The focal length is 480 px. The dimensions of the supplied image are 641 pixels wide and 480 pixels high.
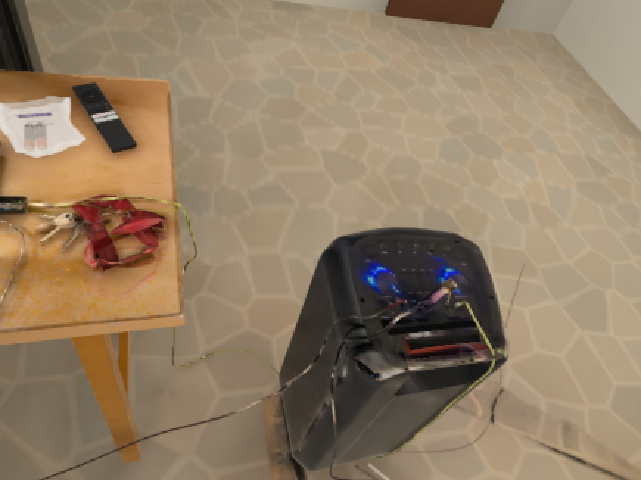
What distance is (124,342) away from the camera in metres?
1.16

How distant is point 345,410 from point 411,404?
5.10 inches

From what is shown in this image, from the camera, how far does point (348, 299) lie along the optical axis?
803 mm

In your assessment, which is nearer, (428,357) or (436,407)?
(428,357)

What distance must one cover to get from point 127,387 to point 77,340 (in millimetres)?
453

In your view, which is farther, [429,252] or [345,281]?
[429,252]

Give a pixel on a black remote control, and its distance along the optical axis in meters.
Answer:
(89, 99), 0.823 meters

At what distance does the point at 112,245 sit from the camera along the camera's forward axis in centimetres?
67.0

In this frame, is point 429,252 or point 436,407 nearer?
point 429,252

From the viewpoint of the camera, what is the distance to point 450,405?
943 millimetres

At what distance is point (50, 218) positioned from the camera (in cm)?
67.5

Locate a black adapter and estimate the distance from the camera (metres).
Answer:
(18, 206), 0.662 metres

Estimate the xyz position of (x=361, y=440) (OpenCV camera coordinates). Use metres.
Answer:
(0.095, 0.443, 1.047)

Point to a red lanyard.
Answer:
(102, 243)

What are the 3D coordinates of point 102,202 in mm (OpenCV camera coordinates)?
(-314, -54, 708)

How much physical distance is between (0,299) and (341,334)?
47.6 cm

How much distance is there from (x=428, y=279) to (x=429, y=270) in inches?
0.83

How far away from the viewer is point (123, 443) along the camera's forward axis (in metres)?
1.11

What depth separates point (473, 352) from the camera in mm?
779

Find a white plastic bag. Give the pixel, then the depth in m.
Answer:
(22, 124), 0.751 m

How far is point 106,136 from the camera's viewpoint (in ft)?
2.56
